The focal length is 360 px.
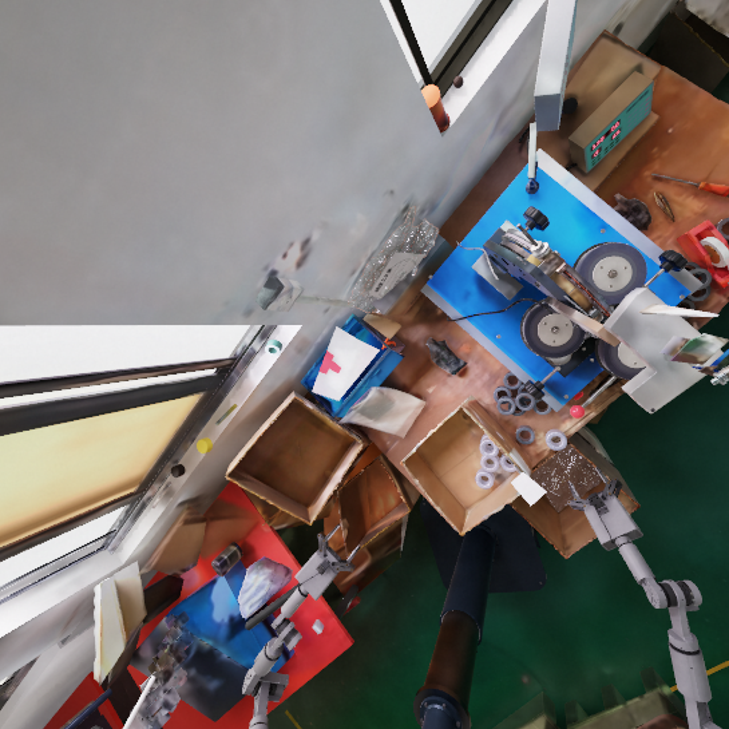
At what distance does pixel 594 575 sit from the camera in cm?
185.8

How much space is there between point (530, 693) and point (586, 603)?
66.5cm

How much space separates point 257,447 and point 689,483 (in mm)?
1969

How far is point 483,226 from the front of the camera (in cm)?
98.9

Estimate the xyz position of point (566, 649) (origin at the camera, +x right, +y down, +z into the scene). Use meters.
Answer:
(1.107, 1.539, 1.960)

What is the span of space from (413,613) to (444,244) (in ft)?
7.535

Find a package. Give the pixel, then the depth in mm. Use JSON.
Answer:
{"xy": [404, 252], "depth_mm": 1085}

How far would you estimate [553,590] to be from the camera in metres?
1.955

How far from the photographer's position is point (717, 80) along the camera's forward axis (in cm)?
127.9

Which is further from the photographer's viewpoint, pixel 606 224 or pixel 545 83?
pixel 606 224

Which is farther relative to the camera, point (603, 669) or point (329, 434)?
point (603, 669)

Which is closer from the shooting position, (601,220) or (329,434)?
(601,220)

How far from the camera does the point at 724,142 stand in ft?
3.036

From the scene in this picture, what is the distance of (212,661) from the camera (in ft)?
5.572

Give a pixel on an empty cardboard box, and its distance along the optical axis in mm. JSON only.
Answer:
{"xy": [285, 467], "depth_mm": 1359}

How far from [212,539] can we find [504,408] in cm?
151.9

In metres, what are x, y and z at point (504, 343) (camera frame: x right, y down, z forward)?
(0.419, -0.067, 1.033)

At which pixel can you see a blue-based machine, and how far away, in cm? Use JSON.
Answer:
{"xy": [483, 262], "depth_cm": 94.8}

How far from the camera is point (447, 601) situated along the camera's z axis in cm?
139.4

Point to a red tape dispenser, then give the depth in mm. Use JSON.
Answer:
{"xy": [709, 257], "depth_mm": 920}

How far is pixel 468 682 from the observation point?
3.639 ft
